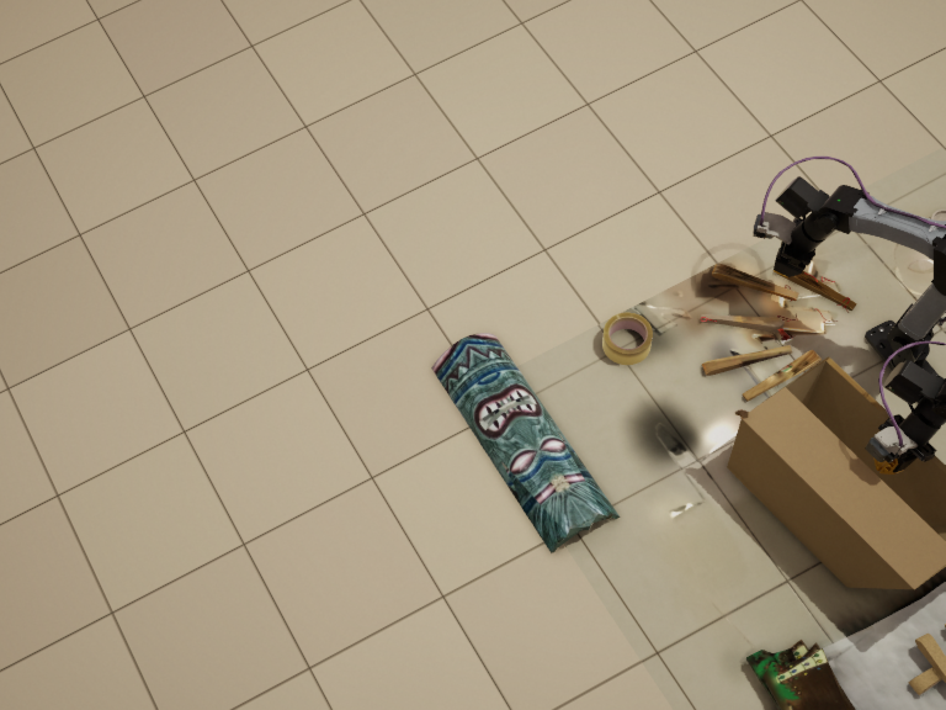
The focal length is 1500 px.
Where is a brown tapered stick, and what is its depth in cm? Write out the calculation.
Pixel: (726, 271)
Opposite edges: (713, 269), (797, 297)
Size in the image = sqrt((797 - 713)^2 + (297 - 269)^2) = 89 px
Real size: about 18.7 cm
Depth = focal length * real size / size in the image = 1500 * 18.7 / 89 = 315.2 cm
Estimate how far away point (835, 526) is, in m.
2.81
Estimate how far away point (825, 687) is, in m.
2.78
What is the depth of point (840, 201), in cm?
287.4
